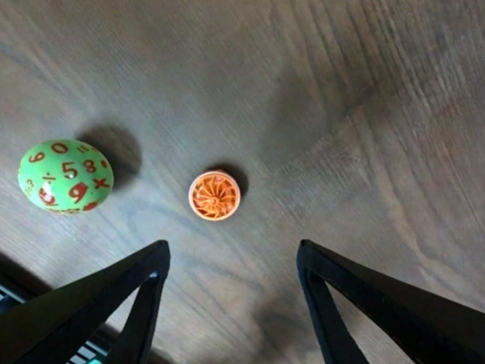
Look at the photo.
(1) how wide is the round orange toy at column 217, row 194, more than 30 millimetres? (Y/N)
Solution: Y
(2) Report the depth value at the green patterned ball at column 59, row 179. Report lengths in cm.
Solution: 14.8 centimetres
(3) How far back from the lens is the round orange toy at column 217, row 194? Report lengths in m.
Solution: 0.190 metres
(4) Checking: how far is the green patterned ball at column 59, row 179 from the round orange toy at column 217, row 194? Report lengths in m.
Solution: 0.123 metres
